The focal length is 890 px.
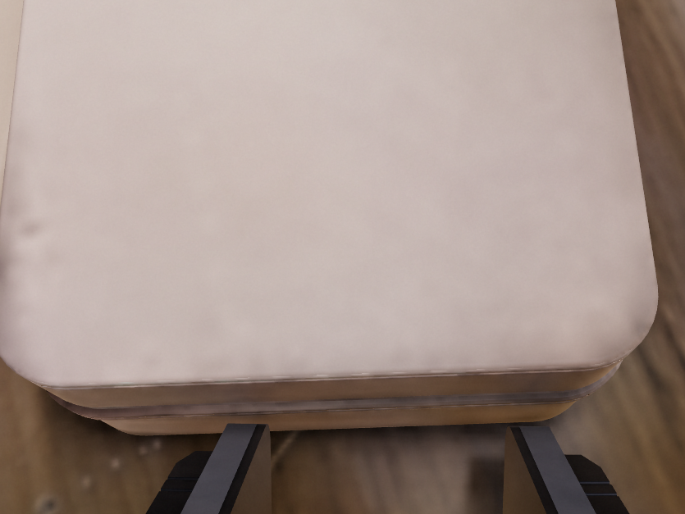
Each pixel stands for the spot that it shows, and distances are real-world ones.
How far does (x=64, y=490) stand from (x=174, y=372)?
2.45 inches

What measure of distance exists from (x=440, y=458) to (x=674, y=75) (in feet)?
0.334

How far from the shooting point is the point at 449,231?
134mm

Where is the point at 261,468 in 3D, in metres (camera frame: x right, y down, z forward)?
(-0.013, 0.034, 0.145)

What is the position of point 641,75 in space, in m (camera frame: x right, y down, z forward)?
(0.068, -0.041, 0.201)

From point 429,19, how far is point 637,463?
9.4 cm

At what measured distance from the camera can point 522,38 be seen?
0.145m

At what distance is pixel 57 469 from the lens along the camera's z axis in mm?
177

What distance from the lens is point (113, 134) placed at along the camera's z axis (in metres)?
0.142

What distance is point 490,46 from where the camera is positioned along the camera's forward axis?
14.4 cm

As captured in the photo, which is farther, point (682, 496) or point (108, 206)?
point (682, 496)

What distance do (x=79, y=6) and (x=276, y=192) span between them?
48mm

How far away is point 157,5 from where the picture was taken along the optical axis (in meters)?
0.149

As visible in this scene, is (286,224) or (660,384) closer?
(286,224)

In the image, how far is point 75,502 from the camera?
6.86 inches

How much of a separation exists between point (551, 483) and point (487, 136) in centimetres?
5.3

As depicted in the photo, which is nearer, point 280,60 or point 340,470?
point 280,60

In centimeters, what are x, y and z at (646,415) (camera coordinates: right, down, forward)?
(6.0, 3.1, 17.5)

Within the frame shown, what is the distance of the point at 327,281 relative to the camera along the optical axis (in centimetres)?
13.2

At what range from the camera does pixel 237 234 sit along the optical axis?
0.443 feet
